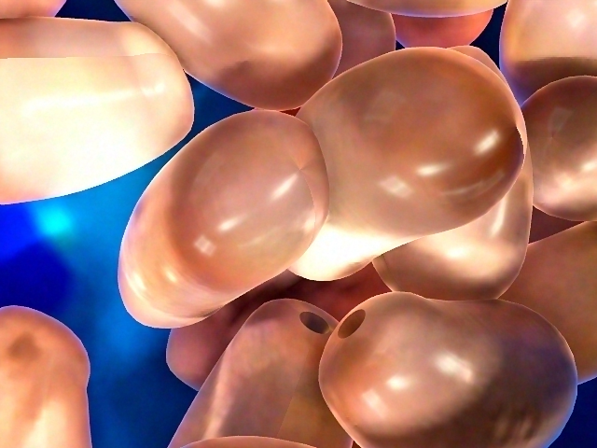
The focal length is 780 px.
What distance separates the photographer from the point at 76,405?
30.6 cm

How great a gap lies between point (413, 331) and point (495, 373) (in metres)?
0.035

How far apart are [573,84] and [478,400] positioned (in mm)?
150

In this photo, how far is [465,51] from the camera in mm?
329

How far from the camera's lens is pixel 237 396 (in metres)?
0.297

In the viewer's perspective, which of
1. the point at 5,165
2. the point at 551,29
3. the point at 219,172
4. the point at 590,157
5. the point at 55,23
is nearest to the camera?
the point at 219,172

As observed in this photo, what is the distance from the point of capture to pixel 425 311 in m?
0.264

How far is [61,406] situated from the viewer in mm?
298

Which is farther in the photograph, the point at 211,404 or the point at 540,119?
the point at 540,119

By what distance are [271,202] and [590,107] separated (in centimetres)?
15.4

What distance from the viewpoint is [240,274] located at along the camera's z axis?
0.258 metres

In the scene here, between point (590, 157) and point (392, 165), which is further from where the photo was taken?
point (590, 157)

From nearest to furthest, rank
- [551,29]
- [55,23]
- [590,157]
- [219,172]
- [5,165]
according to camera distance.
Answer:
[219,172]
[5,165]
[55,23]
[590,157]
[551,29]

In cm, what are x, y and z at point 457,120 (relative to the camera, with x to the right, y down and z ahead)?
(5.1, -3.3, 24.9)

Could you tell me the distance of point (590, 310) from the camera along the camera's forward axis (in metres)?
0.331

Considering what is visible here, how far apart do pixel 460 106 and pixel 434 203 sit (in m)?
0.032

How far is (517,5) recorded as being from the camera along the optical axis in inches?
14.66

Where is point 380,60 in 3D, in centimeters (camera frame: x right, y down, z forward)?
(2.9, -5.7, 27.3)

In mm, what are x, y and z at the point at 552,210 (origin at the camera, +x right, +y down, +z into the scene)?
(111, -6, 342)

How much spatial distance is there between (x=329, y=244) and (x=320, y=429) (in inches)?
2.78

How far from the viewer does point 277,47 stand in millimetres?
314

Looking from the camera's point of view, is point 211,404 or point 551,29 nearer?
point 211,404

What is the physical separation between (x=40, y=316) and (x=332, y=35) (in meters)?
0.167
